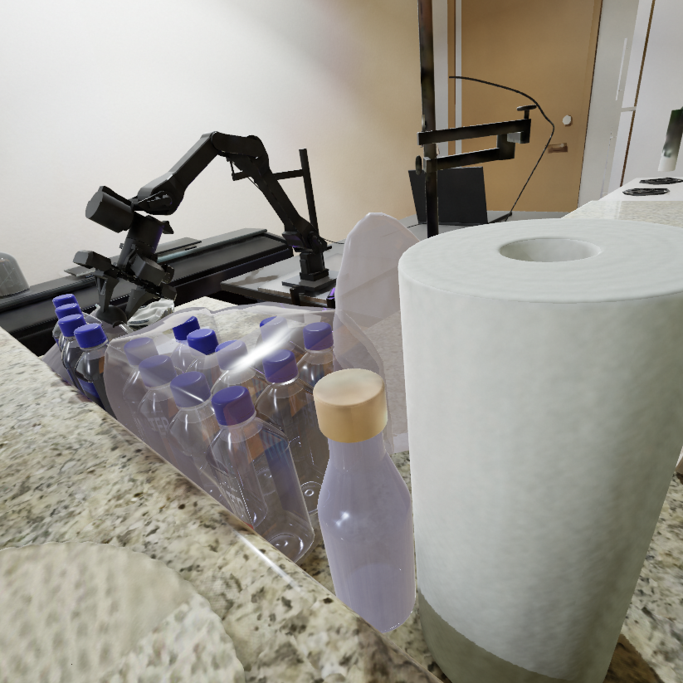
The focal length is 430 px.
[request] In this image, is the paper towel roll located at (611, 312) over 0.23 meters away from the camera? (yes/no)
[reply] No
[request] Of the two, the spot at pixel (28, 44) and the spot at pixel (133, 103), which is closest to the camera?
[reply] The spot at pixel (28, 44)
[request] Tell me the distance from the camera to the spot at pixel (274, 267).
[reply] 1.55 meters
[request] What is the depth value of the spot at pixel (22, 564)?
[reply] 0.29 meters
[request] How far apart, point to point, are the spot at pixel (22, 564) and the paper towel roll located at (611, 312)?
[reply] 0.38 meters
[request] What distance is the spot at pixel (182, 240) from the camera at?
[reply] 2.27 meters
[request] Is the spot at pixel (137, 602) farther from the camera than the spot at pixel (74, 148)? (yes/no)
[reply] No
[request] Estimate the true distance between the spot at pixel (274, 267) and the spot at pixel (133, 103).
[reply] 1.21 meters
